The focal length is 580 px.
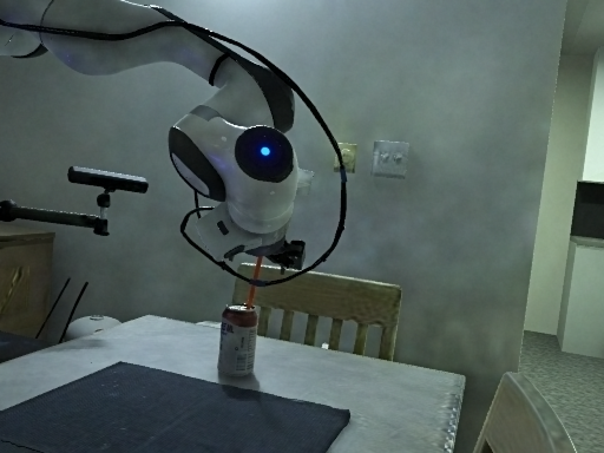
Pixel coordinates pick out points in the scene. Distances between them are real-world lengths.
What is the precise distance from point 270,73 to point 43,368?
0.64 meters

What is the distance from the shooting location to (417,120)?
79.02 inches

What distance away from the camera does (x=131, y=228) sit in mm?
2423

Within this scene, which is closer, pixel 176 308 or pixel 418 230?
pixel 418 230

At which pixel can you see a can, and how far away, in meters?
(232, 317), 1.030 meters

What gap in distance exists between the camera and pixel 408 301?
2.04 m

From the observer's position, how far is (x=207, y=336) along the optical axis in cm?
128.0

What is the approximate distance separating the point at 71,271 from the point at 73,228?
191 millimetres

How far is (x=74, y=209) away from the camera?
8.262ft

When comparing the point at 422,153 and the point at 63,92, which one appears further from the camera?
the point at 63,92

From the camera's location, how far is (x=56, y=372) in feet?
3.22

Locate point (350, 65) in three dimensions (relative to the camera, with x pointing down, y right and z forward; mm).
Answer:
(-574, 175, 2078)

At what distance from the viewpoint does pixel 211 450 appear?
0.76 m

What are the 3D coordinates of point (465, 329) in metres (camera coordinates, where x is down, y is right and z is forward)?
(0.351, 0.555, 1.979)

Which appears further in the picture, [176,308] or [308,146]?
[176,308]

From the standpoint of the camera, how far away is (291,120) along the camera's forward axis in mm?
772

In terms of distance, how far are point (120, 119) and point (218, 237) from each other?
1822 millimetres

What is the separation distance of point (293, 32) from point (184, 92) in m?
0.50
